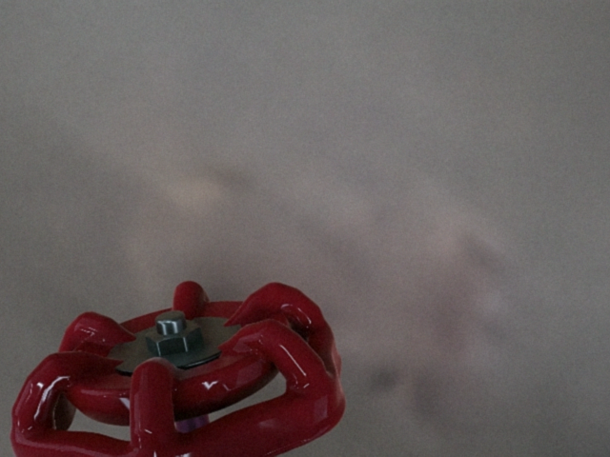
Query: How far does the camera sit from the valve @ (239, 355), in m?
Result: About 0.121 m.
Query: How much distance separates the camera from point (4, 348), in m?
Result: About 0.215 m.
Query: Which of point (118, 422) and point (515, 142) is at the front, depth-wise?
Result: Point (118, 422).
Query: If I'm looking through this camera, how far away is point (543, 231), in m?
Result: About 0.211 m.
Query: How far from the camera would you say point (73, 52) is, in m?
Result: About 0.209 m.
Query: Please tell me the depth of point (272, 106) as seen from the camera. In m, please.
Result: About 0.209 m.
